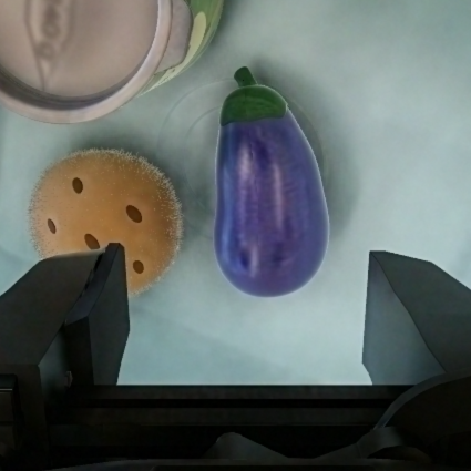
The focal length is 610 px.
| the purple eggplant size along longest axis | 6.6 cm |
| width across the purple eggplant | 3.4 cm |
